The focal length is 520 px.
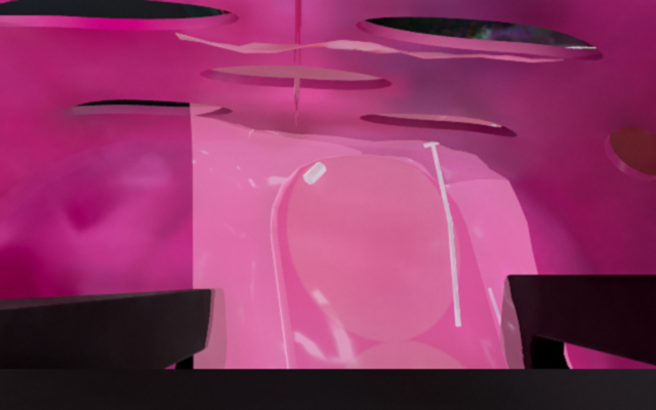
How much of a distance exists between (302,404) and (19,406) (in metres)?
0.012

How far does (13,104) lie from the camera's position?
8.9cm

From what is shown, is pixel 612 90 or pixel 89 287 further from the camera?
pixel 89 287

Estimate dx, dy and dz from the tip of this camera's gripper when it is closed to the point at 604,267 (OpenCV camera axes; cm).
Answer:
(5.0, -0.9, 0.5)

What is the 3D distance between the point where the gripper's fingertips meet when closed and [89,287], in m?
0.057

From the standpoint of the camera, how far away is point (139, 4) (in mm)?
134

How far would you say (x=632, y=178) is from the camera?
0.091m

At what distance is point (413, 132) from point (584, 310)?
0.050 m

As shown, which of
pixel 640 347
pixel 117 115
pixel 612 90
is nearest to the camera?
pixel 640 347

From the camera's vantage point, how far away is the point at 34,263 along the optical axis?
0.110 metres

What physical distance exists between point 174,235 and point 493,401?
10.0 cm

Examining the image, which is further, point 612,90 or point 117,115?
point 117,115

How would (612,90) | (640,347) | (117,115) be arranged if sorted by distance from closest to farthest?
(640,347), (612,90), (117,115)

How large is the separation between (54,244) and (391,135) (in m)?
0.075

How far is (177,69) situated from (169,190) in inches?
1.47

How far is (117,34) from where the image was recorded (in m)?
0.077

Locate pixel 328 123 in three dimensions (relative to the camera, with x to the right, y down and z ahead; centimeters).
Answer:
(0.0, -1.6, 10.4)

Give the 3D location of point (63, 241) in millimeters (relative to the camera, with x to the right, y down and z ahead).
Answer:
(-57, 8, 112)

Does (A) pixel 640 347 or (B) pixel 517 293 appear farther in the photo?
(B) pixel 517 293

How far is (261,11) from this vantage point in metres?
0.073

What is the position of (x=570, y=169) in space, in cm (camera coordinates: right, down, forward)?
(4.7, -0.7, 10.1)

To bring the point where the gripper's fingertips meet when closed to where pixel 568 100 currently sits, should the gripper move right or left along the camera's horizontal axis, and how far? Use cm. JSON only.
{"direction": "right", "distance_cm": 3.3}

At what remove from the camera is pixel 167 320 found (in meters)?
0.069

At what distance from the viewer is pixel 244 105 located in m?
0.098

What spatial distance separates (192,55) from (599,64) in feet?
0.203

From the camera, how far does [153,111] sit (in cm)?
10.2
